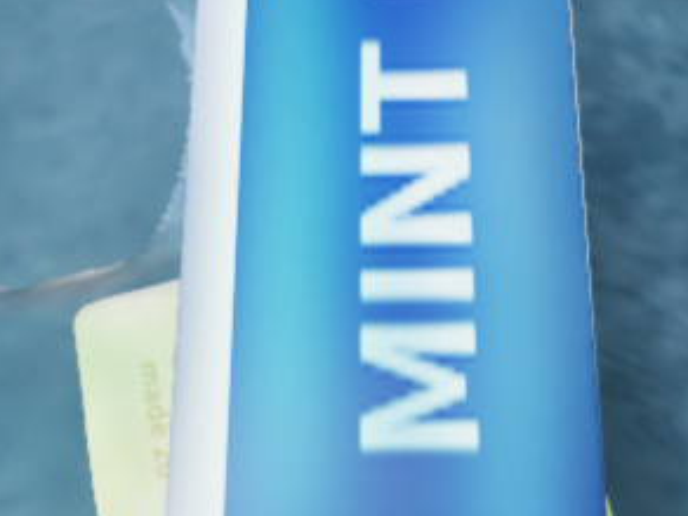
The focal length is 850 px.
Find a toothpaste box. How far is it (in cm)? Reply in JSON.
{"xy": [361, 12], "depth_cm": 11.4}
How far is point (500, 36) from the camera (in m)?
0.113
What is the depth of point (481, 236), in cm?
10.7
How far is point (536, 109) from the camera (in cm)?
11.1
